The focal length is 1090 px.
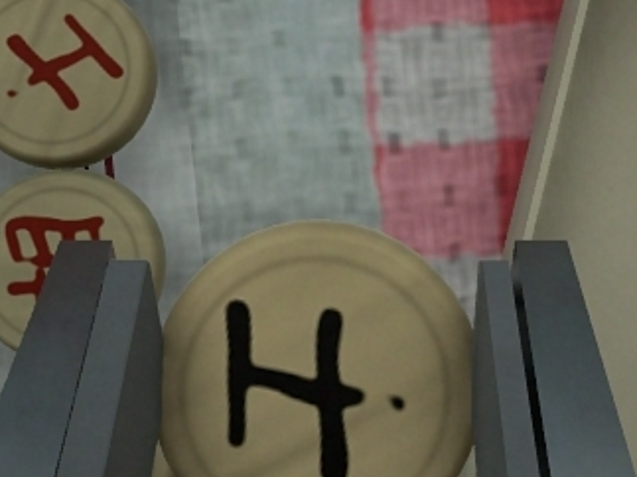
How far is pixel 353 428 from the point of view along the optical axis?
0.092m

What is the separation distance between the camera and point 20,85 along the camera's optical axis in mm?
159

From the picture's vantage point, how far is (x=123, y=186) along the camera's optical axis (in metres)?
0.163

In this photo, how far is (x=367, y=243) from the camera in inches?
3.62

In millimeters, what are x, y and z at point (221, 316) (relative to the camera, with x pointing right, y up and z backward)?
(-8, -6, -92)

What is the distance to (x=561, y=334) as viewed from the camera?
0.257 feet

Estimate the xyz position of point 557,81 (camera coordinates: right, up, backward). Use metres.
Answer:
(0.035, 0.023, -0.158)

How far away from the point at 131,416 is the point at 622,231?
0.362 ft

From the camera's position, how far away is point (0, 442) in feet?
0.240

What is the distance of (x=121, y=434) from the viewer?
0.251ft

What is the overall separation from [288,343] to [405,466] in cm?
1.4

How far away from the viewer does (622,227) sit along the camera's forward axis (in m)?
0.171

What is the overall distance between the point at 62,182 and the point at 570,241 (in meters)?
0.078

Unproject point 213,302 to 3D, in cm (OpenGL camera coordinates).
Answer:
(-0.9, -0.5, -9.2)

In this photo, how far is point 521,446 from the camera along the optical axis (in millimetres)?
71
